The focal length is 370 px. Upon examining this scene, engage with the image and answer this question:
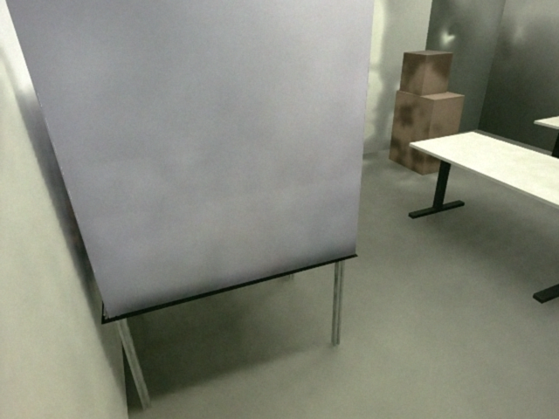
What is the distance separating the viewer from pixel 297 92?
1448mm

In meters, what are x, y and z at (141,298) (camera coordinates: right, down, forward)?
(-0.590, 0.380, 1.610)

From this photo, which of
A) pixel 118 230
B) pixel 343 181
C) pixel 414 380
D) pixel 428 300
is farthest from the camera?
pixel 428 300

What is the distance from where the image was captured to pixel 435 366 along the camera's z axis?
2134 millimetres

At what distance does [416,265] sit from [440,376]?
1031 millimetres

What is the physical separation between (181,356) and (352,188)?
143.5 centimetres

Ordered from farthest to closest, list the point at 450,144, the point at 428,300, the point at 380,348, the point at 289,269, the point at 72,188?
the point at 450,144, the point at 428,300, the point at 380,348, the point at 289,269, the point at 72,188

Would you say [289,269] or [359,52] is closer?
[359,52]

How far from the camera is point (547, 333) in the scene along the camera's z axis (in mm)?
2324

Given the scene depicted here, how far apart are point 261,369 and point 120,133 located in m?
1.524

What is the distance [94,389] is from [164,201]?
0.708 meters

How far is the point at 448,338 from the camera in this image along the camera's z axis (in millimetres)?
2310

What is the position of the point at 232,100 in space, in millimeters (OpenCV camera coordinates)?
(-171, -397, 1369)

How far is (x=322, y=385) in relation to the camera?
2.046 meters

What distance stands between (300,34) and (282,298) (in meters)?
1.828

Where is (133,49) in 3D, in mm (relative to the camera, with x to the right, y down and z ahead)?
(-464, -509, 1190)

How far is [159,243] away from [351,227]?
0.914 meters

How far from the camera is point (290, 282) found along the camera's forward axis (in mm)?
2830

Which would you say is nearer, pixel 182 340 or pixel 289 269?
pixel 289 269

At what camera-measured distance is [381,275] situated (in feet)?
9.423

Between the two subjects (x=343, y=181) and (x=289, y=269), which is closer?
(x=343, y=181)

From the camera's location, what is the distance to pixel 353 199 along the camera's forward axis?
5.873 feet

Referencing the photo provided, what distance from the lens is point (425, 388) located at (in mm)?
2014
